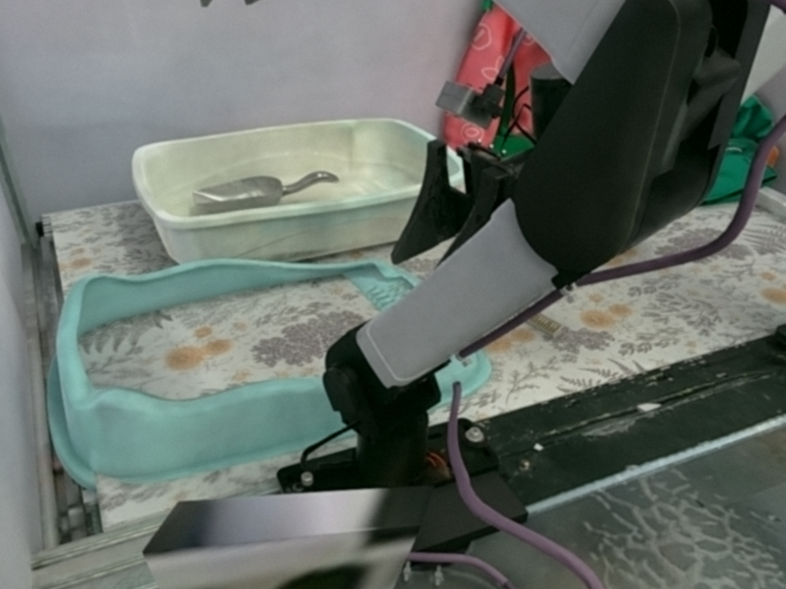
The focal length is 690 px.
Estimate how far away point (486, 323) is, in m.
0.431
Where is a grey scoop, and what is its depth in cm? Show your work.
Pixel: (214, 198)
Edge pixels: (194, 200), (339, 182)
Apparent size = sqrt((339 - 194)^2 + (200 - 182)^2) = 146 px
True size: about 23.5 cm
Distance from the camera = focal length * true size / apparent size = 690 * 23.5 / 146 = 111.1 cm
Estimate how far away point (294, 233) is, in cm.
93.2
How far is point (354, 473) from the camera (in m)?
0.616
